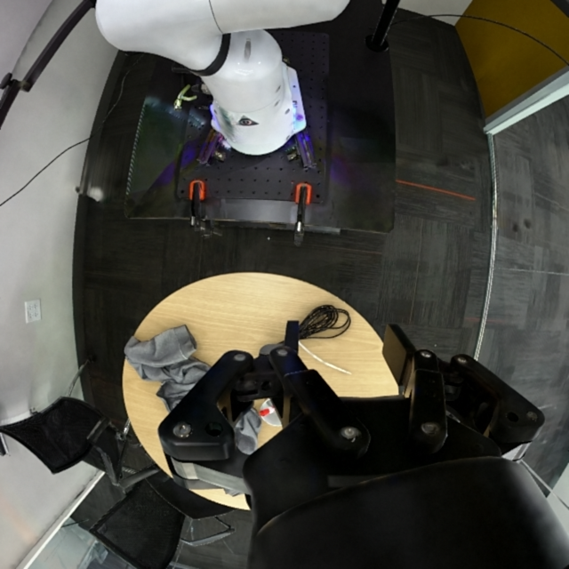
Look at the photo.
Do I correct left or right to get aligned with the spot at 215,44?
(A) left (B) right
A
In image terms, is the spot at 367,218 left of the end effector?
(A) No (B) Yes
A
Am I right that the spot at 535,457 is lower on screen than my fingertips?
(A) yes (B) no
A
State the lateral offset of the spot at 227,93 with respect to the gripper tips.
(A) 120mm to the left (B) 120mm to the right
A
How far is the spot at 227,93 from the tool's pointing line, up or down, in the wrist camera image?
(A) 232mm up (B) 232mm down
A
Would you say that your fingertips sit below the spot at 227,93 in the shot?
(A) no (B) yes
B
